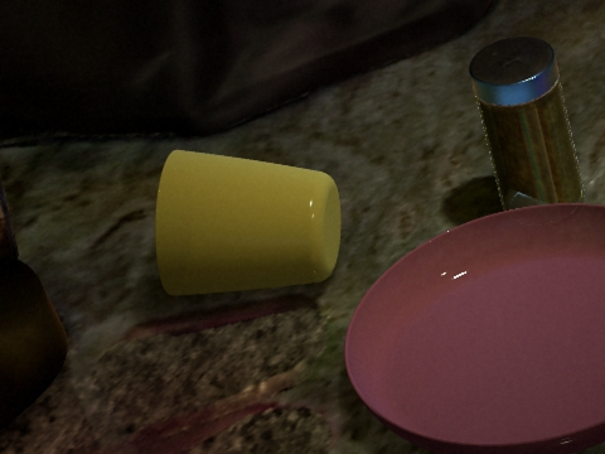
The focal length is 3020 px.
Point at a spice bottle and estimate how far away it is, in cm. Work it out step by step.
Position in the image: (545, 170)
Edge pixels: (490, 158), (572, 140)
Size in pixels = sqrt((572 - 490)**2 + (158 - 140)**2) = 84 px
Physical size ~ 4.3 cm
Depth = focal length * physical size / size in pixels = 3020 * 4.3 / 84 = 154.6 cm
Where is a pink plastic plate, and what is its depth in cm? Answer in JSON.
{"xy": [485, 371], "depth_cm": 148.4}
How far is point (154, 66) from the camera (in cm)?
173.3
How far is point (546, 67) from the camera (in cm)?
152.4
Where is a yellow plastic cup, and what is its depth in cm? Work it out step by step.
Position in the image: (243, 244)
Edge pixels: (155, 222), (341, 222)
Size in pixels = 341 - 155 = 186 px
Physical size ~ 9.9 cm
Depth = focal length * physical size / size in pixels = 3020 * 9.9 / 186 = 160.7 cm
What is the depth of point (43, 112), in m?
1.74
